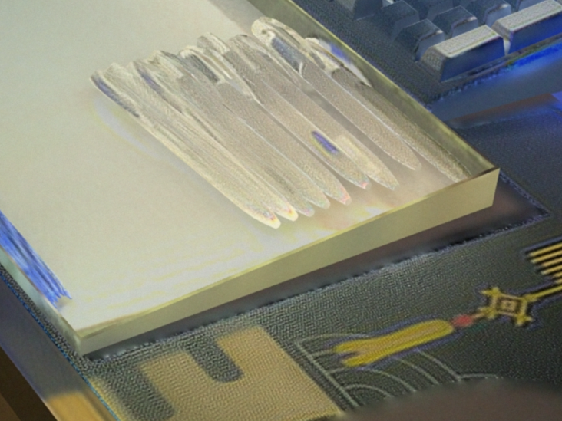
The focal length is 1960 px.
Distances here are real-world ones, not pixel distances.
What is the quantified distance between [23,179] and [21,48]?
0.10 m

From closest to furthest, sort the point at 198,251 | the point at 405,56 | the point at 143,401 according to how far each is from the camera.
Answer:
the point at 143,401 < the point at 198,251 < the point at 405,56

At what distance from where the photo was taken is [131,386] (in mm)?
700

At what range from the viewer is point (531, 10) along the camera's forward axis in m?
0.90

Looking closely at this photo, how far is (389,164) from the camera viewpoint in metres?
0.84

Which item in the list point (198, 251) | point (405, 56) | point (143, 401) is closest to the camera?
point (143, 401)

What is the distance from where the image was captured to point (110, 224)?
777mm

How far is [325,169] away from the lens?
2.660ft

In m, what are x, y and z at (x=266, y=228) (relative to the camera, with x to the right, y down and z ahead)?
(-0.006, 0.007, 0.787)

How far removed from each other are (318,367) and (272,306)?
1.53 inches

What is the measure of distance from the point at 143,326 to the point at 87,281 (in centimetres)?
3.6

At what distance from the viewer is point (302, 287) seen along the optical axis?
2.494ft

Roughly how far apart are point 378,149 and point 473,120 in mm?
56

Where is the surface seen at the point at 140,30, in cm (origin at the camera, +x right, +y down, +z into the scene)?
(-6.5, -8.4, 90.8)

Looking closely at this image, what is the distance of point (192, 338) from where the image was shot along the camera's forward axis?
0.73m

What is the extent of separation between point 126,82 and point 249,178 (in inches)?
3.21

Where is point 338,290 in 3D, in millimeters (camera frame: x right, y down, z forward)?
(22, 31, 761)

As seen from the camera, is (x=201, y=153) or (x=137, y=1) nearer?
(x=201, y=153)

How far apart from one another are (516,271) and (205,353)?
14.1cm

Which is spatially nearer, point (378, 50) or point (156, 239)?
point (156, 239)

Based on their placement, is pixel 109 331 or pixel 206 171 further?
pixel 206 171

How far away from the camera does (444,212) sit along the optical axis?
2.634ft

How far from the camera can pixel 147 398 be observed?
27.37 inches
